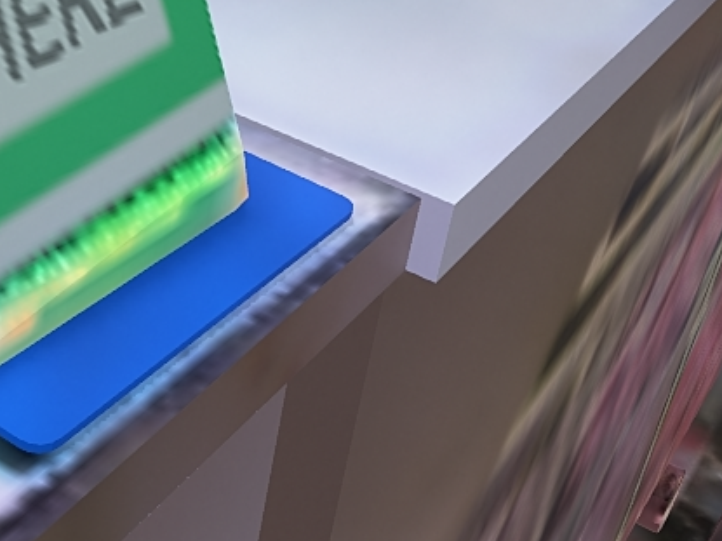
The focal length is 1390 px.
### please estimate depth for point (x=152, y=44)
Give it in centimetres. Digits only.
27.4

### What is the depth value of the blue flat slab at pixel (x=293, y=207) (centimetres)? Digits only.
30.1

### What depth does the camera see point (x=72, y=9) at (centimetres)? Digits only.
26.0

### Tell me the distance from the viewpoint to point (x=140, y=136). Give it in centimetres. Digits only.
26.8

### Give the depth of point (x=30, y=322) relative to the camera. Give it in centimetres. Digits only.
24.4

### Depth reading at point (x=185, y=79) (centimetres)? Digits only.
27.9

